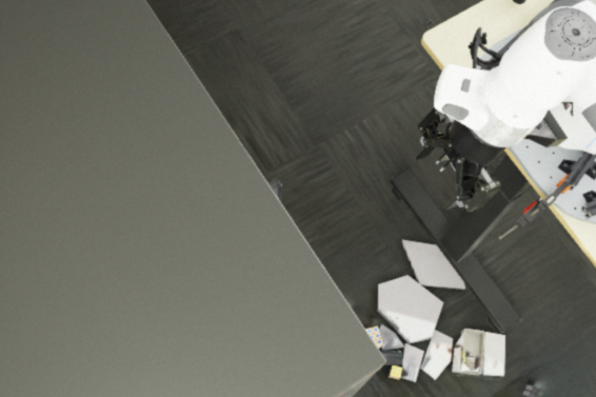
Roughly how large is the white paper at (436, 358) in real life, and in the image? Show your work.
Physical size ≈ 13.8 cm
Endpoints: (430, 376), (446, 334)
Size in pixels = √((446 - 430)² + (376 - 334)²) = 45 px
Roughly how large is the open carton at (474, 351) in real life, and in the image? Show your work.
Physical size ≈ 15.3 cm
Endpoints: (454, 350), (505, 355)
Size in pixels = √((505 - 454)² + (355 - 350)²) = 51 px
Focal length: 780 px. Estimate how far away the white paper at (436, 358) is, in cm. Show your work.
Distance from the camera = focal length × physical size / size in pixels = 780 × 13.8 / 45 = 239.2 cm
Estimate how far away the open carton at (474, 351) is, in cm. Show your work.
Distance from the camera = focal length × physical size / size in pixels = 780 × 15.3 / 51 = 234.0 cm
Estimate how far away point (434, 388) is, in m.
2.34
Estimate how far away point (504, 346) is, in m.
2.35
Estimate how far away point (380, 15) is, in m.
2.79
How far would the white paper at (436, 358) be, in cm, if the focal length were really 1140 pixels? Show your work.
Distance from the camera = focal length × physical size / size in pixels = 1140 × 13.8 / 45 = 349.6 cm
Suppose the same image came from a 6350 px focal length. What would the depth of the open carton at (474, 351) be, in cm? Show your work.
Distance from the camera = focal length × physical size / size in pixels = 6350 × 15.3 / 51 = 1905.0 cm
